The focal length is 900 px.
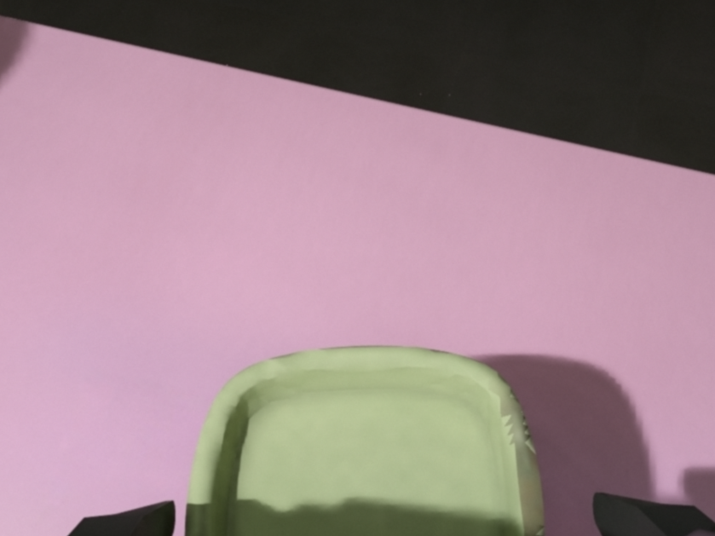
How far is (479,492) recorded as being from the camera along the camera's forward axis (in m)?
0.221

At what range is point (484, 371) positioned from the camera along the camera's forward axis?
0.229 m

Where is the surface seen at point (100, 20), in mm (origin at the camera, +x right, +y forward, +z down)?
(-435, 1533, -418)

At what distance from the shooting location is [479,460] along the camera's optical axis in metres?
0.226

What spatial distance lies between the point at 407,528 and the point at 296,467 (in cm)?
3.2

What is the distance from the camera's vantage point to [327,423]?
23.2cm

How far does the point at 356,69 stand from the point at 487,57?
0.714 ft

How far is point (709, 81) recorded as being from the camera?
1.448 m

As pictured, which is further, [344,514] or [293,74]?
[293,74]

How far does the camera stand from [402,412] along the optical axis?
0.234 m

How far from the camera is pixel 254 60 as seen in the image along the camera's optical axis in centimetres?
147.7

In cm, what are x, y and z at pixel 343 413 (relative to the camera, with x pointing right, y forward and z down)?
(-0.4, 23.4, 3.8)

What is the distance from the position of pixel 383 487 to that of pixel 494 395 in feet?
0.119

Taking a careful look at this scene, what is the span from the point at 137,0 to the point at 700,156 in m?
0.967

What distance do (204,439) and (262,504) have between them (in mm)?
21

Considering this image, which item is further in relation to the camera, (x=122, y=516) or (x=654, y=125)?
(x=654, y=125)

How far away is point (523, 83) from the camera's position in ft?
4.738

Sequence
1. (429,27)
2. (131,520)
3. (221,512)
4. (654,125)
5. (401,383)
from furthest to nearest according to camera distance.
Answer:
(429,27)
(654,125)
(401,383)
(221,512)
(131,520)

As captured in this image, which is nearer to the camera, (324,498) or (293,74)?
(324,498)

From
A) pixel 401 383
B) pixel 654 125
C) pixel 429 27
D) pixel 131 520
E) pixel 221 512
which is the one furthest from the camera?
pixel 429 27

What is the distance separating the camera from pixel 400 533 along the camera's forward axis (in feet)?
0.707

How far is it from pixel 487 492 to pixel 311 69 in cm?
130.3

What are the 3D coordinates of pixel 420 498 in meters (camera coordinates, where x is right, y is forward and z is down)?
(0.015, 0.220, 0.057)
